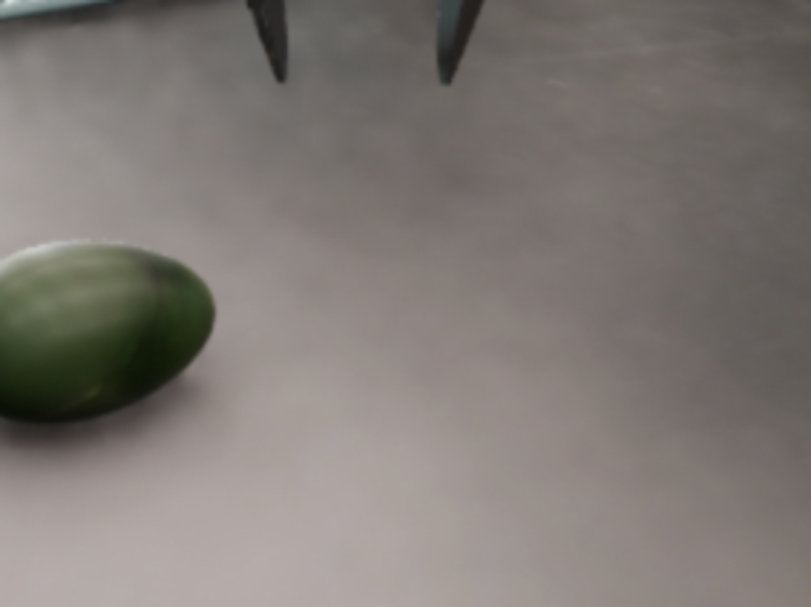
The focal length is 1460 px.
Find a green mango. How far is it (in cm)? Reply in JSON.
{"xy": [110, 349], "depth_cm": 50.0}
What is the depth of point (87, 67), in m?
0.79
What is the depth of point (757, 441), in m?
0.59
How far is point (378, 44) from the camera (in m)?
0.88
